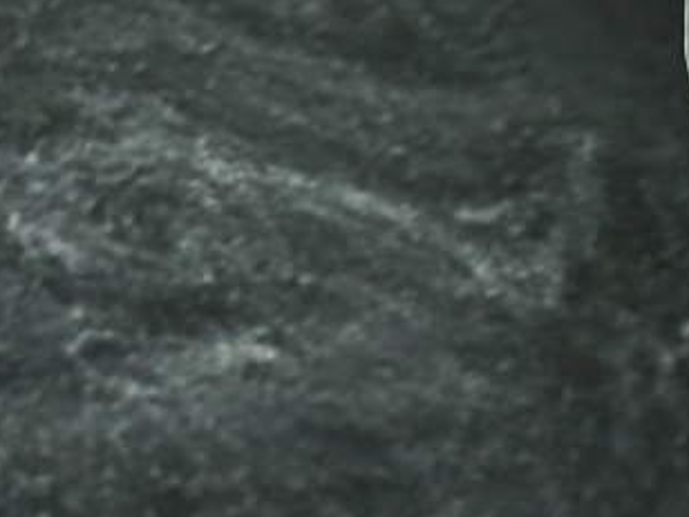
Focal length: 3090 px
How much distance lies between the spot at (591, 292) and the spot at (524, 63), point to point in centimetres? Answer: 5.9 centimetres
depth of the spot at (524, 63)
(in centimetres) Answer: 61.5 centimetres
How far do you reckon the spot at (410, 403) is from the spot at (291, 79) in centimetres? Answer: 8.8 centimetres
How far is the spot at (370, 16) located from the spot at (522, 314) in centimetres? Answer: 8.7 centimetres
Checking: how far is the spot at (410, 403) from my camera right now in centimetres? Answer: 58.0 centimetres
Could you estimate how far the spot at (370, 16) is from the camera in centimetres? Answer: 63.7 centimetres
